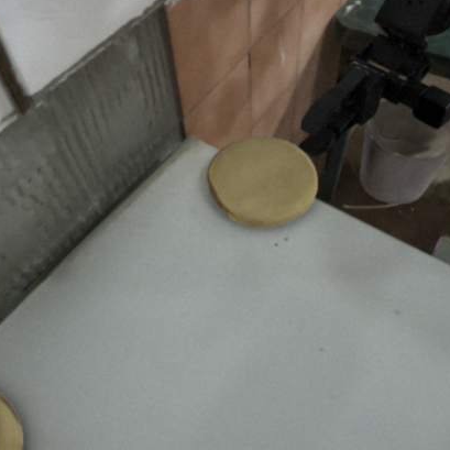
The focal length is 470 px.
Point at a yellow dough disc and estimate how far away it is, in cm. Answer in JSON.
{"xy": [245, 189], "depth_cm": 61.7}
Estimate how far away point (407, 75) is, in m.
0.74
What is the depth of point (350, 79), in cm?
67.5
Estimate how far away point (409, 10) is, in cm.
68.5
